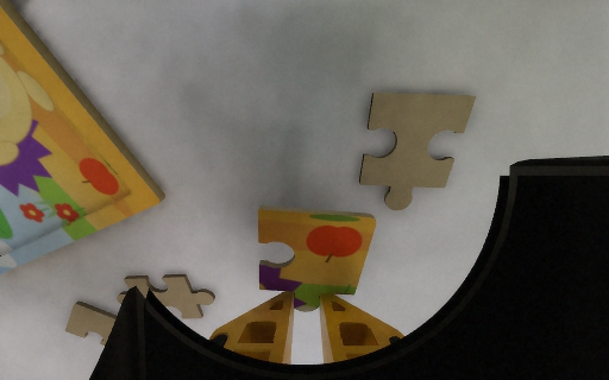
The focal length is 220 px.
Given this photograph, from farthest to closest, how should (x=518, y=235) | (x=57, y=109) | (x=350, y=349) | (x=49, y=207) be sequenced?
1. (x=49, y=207)
2. (x=57, y=109)
3. (x=350, y=349)
4. (x=518, y=235)

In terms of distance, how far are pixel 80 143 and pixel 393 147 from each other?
0.150 m

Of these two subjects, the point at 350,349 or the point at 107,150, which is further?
the point at 107,150

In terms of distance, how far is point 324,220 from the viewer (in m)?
0.077

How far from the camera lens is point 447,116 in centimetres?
9.3

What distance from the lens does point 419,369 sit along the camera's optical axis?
0.044ft

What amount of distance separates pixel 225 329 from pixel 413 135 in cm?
10.8

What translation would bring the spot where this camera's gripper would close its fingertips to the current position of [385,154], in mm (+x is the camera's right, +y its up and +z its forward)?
(38, 68, 2)

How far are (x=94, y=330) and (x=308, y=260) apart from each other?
206mm

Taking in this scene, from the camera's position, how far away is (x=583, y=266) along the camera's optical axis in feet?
0.043

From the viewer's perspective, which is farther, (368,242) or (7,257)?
(7,257)

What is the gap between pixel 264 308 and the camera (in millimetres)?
86

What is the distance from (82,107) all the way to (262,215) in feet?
0.314

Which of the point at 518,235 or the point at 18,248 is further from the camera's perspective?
the point at 18,248

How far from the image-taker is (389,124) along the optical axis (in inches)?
3.76

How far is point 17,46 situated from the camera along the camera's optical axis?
8.5cm

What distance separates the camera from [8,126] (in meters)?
0.102

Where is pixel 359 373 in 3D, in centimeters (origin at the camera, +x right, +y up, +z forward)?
(0.3, -1.1, 1.3)

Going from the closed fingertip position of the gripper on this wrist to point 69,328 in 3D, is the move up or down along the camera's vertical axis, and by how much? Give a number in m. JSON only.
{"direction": "down", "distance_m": 0.058}

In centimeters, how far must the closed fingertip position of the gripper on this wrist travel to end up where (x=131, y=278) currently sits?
12.4

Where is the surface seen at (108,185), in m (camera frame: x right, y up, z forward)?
(-0.103, 0.002, 0.114)

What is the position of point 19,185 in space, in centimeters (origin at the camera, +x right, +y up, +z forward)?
(-15.3, 0.2, 11.6)

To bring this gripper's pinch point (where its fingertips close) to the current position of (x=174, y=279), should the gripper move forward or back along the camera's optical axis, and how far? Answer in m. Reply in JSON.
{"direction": "forward", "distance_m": 0.041}

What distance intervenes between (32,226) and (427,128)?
222 mm

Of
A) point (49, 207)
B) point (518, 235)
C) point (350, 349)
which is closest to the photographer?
point (518, 235)

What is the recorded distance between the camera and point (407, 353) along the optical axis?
14 mm

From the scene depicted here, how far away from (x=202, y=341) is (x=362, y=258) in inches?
3.13
